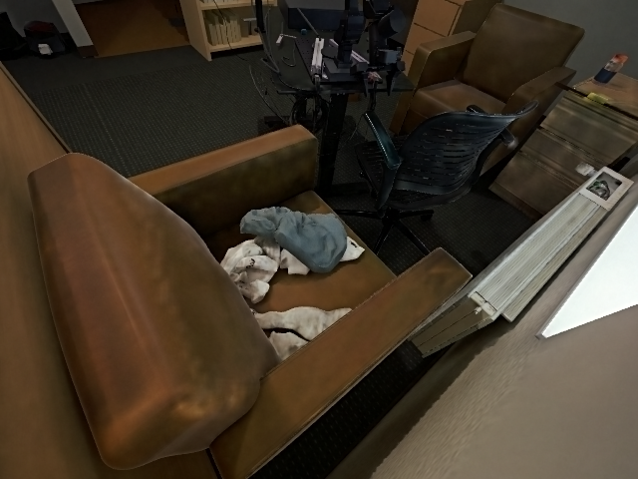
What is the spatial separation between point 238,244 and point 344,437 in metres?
0.821

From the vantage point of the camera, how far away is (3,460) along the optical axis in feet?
0.745

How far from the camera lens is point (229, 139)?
6.584 ft

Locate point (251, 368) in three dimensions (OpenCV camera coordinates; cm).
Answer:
(-12.4, 23.8, 49.1)

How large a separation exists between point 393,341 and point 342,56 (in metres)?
1.051

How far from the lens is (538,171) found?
5.335 ft

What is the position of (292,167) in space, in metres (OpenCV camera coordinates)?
(-0.098, -0.268, 0.990)

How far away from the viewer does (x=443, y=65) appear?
6.038ft

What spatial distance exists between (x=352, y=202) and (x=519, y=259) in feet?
3.440

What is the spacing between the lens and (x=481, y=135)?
86.2 centimetres

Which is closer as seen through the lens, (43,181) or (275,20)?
(43,181)

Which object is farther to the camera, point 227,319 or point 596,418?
point 227,319

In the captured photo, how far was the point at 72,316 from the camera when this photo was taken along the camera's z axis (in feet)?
1.211

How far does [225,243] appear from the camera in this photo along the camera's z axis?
0.936m

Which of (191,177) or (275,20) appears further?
(275,20)

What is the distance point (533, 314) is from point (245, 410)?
712 mm

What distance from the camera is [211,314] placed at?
480 mm

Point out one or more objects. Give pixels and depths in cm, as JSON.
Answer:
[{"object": "heaped white sock", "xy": [255, 249], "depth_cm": 86.6}, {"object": "grey blue cloth", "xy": [325, 233], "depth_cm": 91.3}, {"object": "armchair", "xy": [128, 246], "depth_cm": 43.9}, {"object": "black office chair", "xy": [490, 130], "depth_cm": 84.8}]
